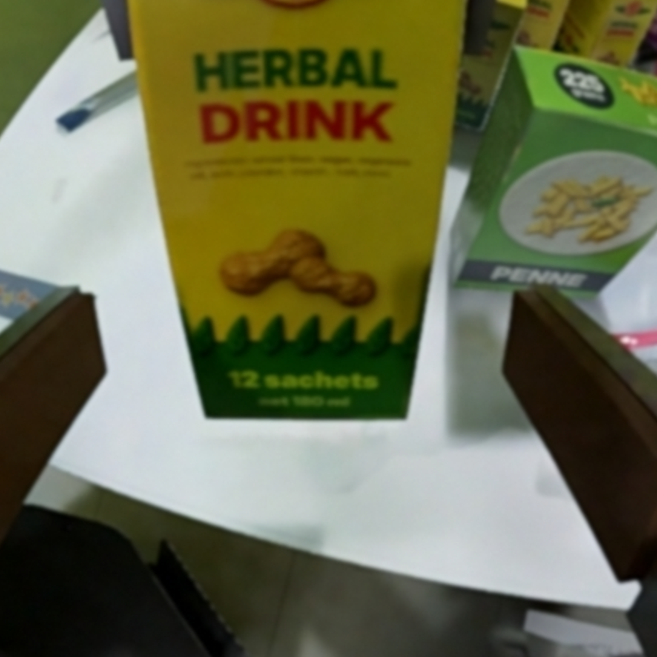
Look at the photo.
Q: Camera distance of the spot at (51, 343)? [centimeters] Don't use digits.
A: Six centimetres
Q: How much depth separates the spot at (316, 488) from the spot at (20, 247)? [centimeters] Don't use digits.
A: Six centimetres
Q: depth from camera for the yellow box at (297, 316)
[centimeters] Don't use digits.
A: Ten centimetres
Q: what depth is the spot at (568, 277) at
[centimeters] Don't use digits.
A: Twenty-nine centimetres
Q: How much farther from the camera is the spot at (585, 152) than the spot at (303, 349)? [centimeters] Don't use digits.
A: Eight centimetres
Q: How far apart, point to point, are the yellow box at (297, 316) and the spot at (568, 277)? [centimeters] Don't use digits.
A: Twenty-three centimetres
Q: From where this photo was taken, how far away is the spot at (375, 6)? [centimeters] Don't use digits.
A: Six centimetres
